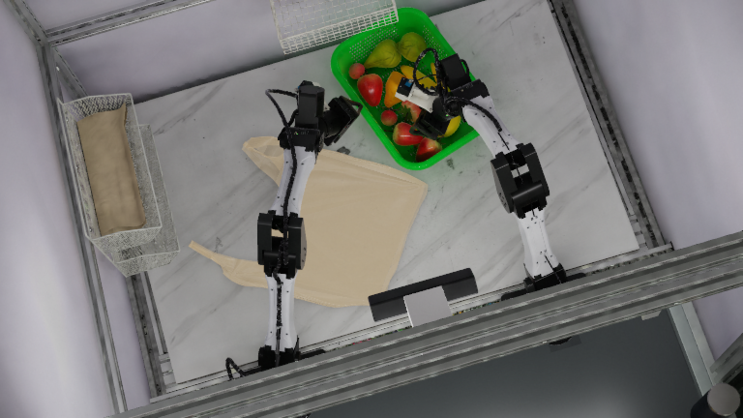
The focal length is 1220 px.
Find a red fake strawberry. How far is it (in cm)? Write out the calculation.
Position in the image: (373, 85)
Opposite edges: (365, 100), (375, 74)
Apparent size = √((375 − 365)² + (100 − 74)²) = 28 px
Physical size ≈ 6.7 cm
Depth = focal length × physical size ÷ apparent size = 1220 × 6.7 ÷ 28 = 291.9 cm
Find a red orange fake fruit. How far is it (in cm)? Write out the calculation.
Position in the image: (405, 139)
Opposite edges: (393, 124), (414, 145)
Apparent size = √((414 − 393)² + (145 − 124)²) = 30 px
Physical size ≈ 7.0 cm
Depth = focal length × physical size ÷ apparent size = 1220 × 7.0 ÷ 30 = 284.7 cm
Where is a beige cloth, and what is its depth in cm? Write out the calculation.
Position in the image: (118, 182)
Opposite edges: (88, 174), (133, 165)
Apparent size = √((133 − 88)² + (174 − 165)²) = 46 px
Physical size ≈ 10.1 cm
Depth = focal length × physical size ÷ apparent size = 1220 × 10.1 ÷ 46 = 267.9 cm
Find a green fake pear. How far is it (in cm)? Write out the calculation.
Position in the image: (393, 54)
Opposite edges: (370, 53), (400, 52)
Apparent size = √((400 − 370)² + (53 − 52)²) = 30 px
Physical size ≈ 7.4 cm
Depth = focal length × physical size ÷ apparent size = 1220 × 7.4 ÷ 30 = 300.9 cm
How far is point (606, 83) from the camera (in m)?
2.969
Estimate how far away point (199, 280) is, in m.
2.846
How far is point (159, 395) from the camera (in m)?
2.812
